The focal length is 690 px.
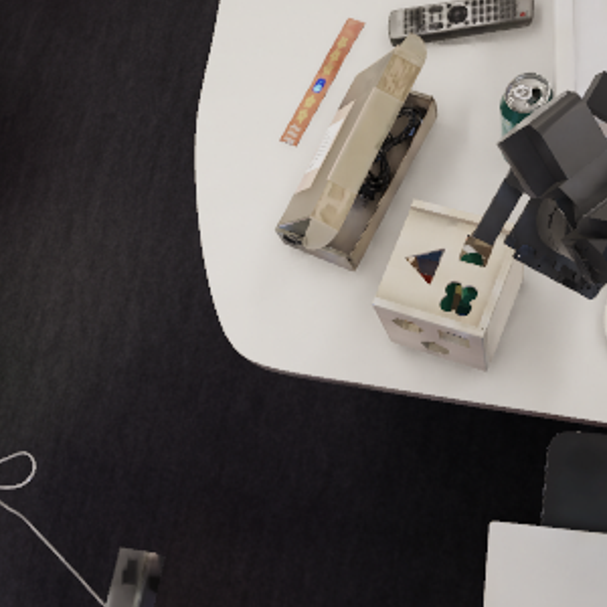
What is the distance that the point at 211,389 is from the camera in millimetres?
1846

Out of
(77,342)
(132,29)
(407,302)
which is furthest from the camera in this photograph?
(132,29)

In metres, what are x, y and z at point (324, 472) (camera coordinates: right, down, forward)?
(0.052, 0.426, 1.674)

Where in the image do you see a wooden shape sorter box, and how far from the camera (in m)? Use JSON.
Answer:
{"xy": [427, 221], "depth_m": 0.863}

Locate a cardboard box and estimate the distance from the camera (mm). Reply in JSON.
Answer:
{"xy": [336, 209], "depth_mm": 916}

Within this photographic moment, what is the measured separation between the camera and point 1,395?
6.670 ft

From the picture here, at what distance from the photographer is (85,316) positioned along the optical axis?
2.04 metres

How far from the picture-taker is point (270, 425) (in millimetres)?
1761

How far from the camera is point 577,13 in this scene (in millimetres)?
922

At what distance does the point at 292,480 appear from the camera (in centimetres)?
169.0

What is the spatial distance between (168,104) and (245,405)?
3.206 ft

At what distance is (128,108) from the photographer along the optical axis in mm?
2266

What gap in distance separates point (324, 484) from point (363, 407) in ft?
0.71

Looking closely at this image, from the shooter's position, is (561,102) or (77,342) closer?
(561,102)

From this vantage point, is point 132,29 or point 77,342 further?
point 132,29

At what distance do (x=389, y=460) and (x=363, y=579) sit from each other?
0.969 ft

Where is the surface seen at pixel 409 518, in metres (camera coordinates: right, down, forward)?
(0.253, 0.516, 1.573)

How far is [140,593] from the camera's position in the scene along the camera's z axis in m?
0.35

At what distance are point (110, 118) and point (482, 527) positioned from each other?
5.387ft
